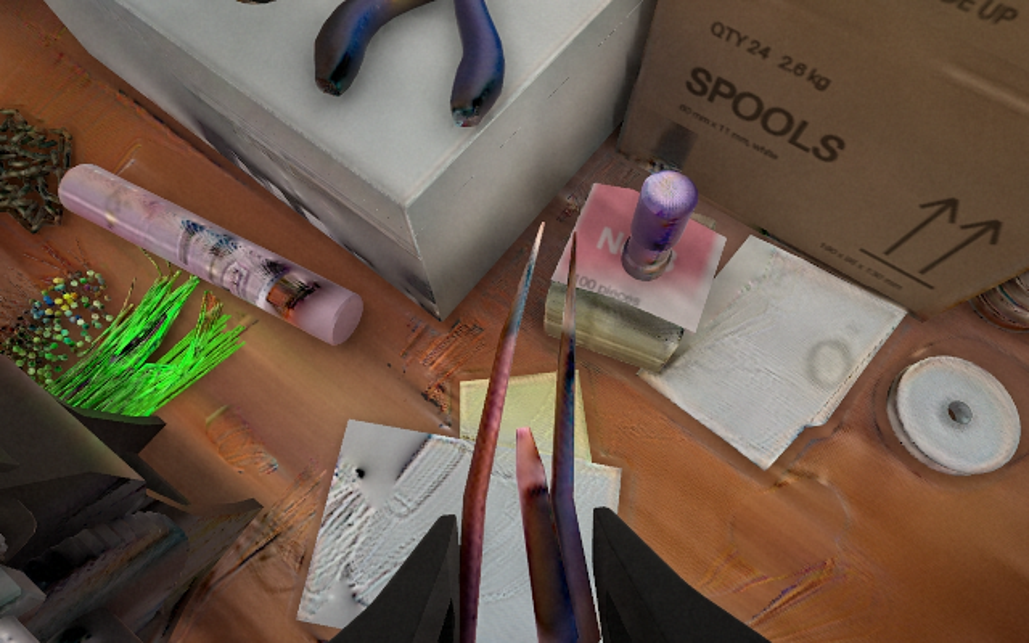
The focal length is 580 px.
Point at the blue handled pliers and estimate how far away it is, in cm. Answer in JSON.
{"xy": [483, 68], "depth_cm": 20.7}
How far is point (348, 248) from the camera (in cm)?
31.2
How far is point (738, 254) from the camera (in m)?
0.32
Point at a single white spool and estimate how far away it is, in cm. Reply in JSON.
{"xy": [930, 420], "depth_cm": 27.6}
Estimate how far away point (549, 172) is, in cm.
29.9
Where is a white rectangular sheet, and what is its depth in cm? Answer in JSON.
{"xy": [787, 325], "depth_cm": 30.2}
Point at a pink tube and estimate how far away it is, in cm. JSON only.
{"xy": [209, 254], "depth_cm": 28.8}
